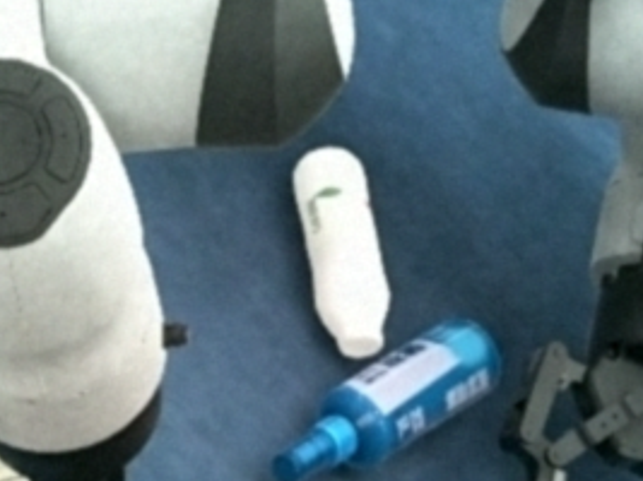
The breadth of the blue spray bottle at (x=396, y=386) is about 0.04 m.
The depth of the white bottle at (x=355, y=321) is 2.95 m.
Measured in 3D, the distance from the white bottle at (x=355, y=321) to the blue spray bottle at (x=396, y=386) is 0.05 m.
